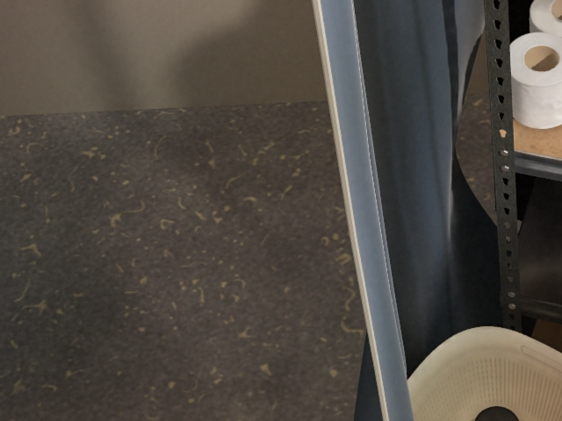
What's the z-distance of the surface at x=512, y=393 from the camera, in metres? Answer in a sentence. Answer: It's about 2.59 m away.
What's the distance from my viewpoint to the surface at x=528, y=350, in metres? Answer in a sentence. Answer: It's roughly 2.51 m from the lens.
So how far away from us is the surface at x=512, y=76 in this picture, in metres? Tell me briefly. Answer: Around 2.21 m.
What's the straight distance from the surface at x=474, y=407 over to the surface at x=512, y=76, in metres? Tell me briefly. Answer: 0.67 m
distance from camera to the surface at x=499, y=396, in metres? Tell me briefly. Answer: About 2.61 m from the camera.
